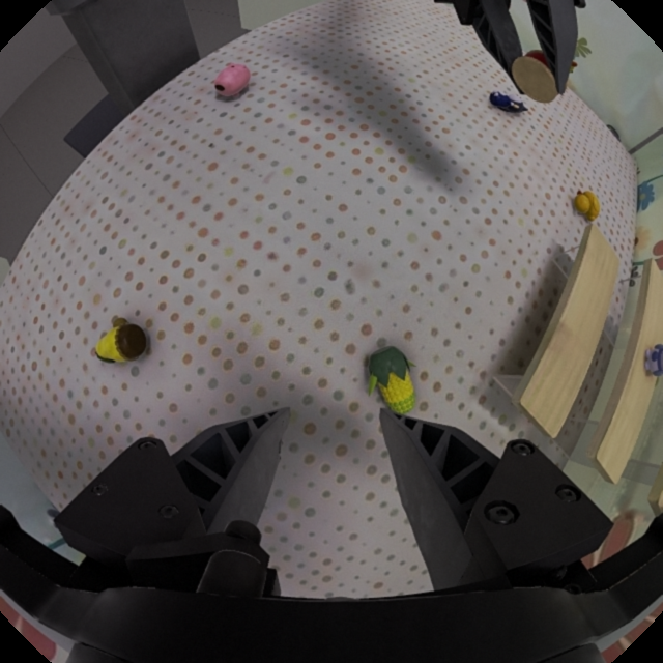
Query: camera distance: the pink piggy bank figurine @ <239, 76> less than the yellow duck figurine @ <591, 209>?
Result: Yes
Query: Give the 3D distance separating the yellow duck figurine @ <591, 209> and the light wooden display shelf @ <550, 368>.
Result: 24.9 cm
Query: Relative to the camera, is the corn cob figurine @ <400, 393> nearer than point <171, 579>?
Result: No
